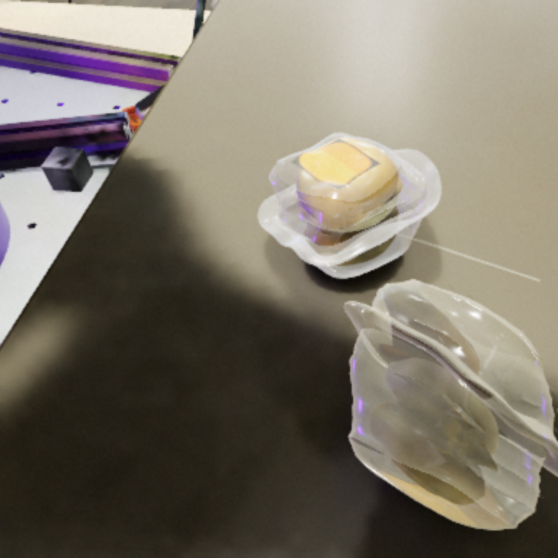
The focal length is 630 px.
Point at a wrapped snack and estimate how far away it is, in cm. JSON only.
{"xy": [471, 387], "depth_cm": 10.0}
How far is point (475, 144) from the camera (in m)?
0.206
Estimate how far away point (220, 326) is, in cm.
15.4
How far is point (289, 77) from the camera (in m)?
0.236
